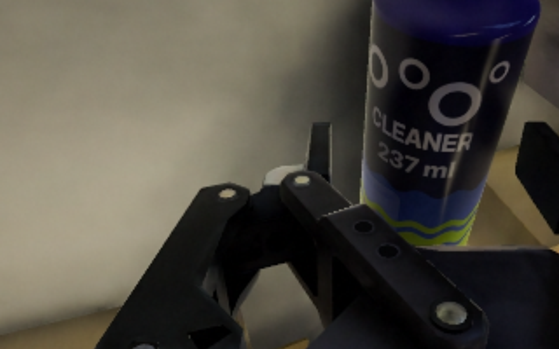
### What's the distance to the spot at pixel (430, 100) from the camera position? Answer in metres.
0.136 m

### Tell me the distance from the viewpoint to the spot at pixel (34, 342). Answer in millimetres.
211 mm

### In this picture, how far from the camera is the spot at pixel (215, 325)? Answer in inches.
3.2 in

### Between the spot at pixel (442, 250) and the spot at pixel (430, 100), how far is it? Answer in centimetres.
5.5 cm

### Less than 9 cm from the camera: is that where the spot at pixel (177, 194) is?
No

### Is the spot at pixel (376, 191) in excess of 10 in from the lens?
No

